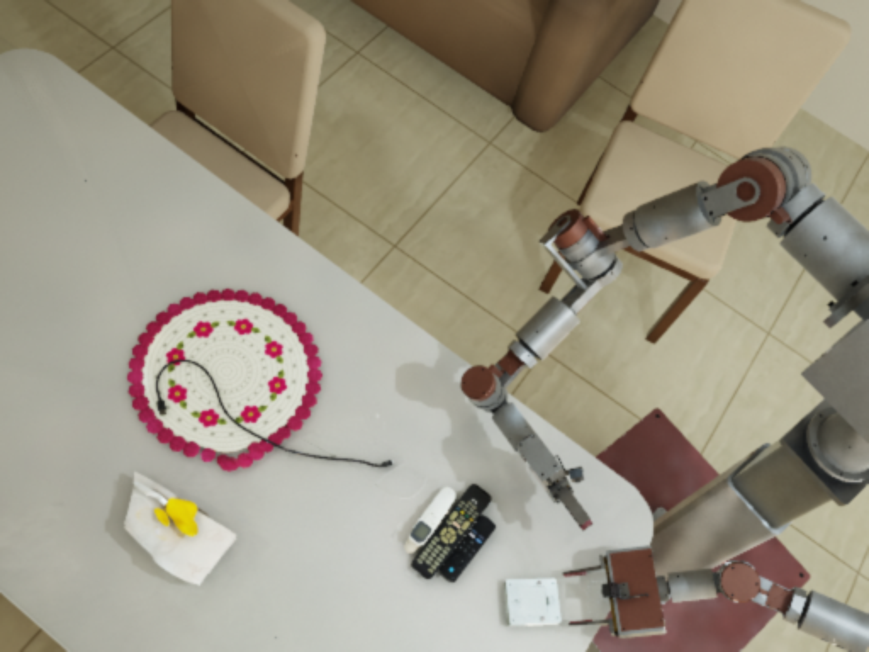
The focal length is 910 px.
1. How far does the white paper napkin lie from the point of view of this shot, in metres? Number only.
1.60
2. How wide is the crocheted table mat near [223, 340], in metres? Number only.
0.37
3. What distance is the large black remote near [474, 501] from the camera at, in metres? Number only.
1.77
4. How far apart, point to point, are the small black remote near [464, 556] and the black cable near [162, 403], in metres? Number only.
0.65
